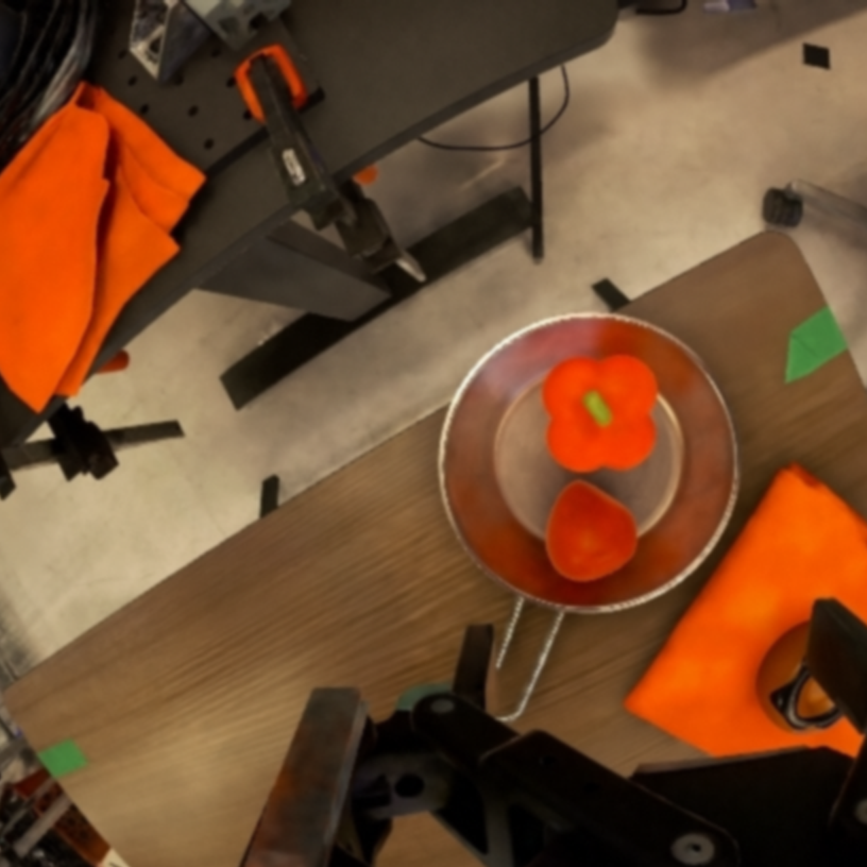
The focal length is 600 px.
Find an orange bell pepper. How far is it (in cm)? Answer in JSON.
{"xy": [595, 435], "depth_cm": 22.8}
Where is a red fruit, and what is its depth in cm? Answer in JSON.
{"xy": [582, 544], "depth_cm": 25.3}
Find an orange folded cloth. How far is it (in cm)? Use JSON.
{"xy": [78, 203], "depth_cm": 24.1}
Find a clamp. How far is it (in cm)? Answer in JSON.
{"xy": [305, 184], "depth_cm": 22.1}
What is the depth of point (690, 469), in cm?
28.3
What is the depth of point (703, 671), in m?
0.289
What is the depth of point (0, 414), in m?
0.285
